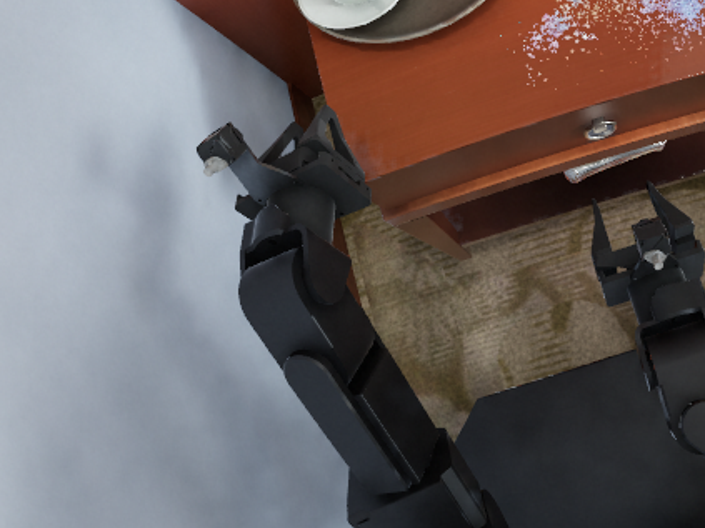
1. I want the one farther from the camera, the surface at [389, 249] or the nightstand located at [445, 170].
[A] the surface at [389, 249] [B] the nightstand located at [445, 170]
[A] the surface at [389, 249]
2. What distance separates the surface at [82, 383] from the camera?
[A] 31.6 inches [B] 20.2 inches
[B] 20.2 inches
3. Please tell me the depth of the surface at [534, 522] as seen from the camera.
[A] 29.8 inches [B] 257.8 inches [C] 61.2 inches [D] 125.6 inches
[A] 29.8 inches
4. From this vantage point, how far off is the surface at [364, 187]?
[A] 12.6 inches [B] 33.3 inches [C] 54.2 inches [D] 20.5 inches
[D] 20.5 inches
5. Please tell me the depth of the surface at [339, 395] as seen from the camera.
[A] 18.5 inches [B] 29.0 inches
[A] 18.5 inches
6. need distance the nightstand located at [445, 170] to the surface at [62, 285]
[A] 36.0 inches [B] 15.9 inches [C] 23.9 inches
[B] 15.9 inches
